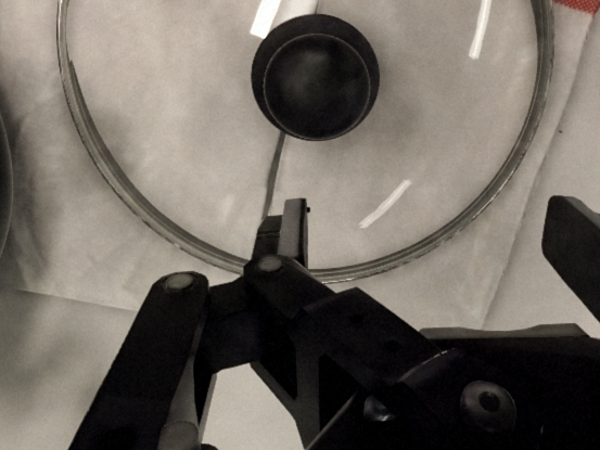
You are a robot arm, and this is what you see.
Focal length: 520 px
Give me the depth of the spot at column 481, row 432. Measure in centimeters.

7 centimeters.

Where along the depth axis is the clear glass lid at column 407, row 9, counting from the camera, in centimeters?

22 centimeters.

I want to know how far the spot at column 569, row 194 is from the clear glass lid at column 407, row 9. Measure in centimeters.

16 centimeters.

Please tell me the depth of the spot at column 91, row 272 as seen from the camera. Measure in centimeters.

31 centimeters.

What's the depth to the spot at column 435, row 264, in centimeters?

31 centimeters.

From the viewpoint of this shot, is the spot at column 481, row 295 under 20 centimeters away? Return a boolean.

False

